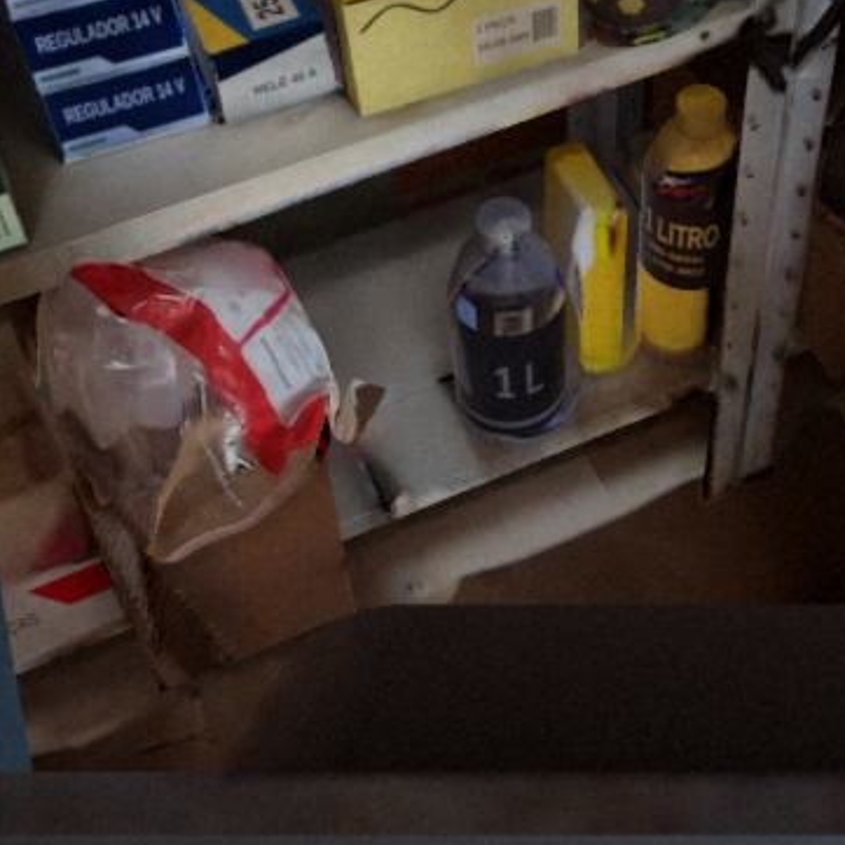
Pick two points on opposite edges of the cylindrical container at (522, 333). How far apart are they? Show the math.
True size ≈ 8.6 cm
Edges: (451, 333), (566, 333)
Size in pixels = 566 - 451 = 115 px
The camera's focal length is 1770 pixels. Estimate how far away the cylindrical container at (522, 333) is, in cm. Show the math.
Distance = focal length × true size / size in pixels = 1770 × 8.6 / 115 = 132.4 cm
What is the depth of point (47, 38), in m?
0.968
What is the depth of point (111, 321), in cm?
104.5
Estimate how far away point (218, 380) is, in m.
1.050
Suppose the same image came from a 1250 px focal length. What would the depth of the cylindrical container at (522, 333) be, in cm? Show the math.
Distance = focal length × true size / size in pixels = 1250 × 8.6 / 115 = 93.5 cm
